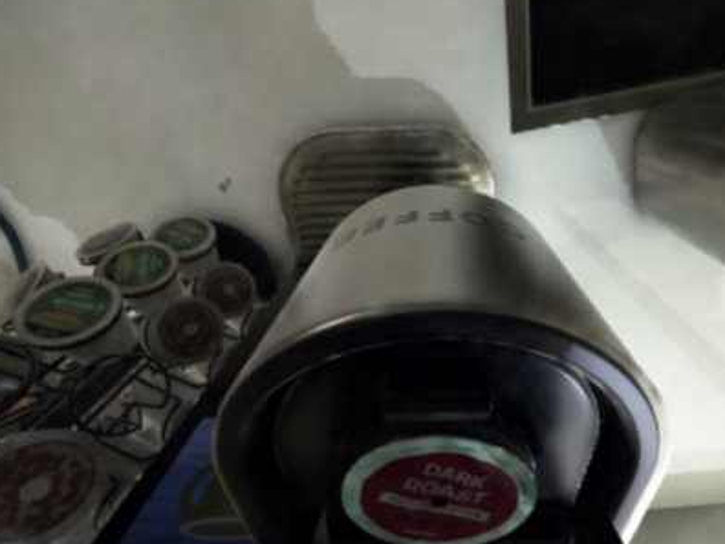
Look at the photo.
How far does the point at column 464, row 282 lie from the point of view of this shot? -> approximately 69 mm
How far does the black coffee pod carousel seen at column 101, row 381 lie from the point of view of this shot? -> approximately 292 mm
How far does the point at column 240, row 189 lie from the point of view of this shot? -> approximately 383 mm
